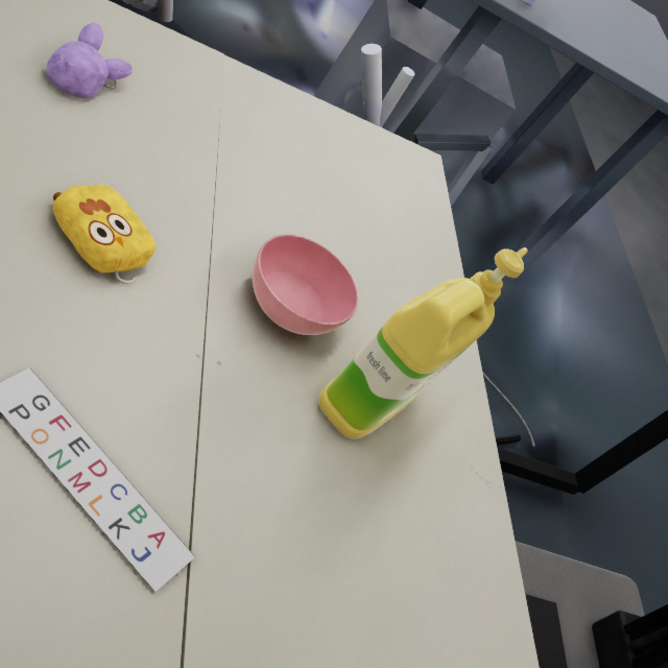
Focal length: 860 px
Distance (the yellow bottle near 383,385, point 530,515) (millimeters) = 1421
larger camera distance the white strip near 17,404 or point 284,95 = point 284,95
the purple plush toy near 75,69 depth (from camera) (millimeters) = 1024
